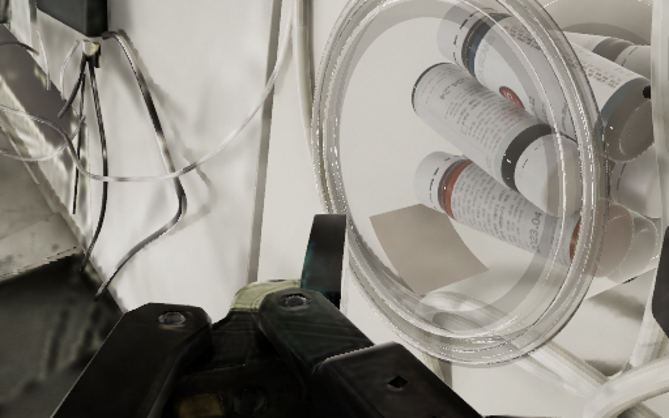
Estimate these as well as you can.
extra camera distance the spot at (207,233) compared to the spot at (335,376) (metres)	0.480
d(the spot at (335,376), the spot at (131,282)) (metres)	0.695
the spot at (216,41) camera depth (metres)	0.502
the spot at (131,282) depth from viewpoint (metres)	0.759
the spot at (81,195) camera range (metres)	0.849
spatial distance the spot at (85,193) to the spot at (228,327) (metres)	0.756
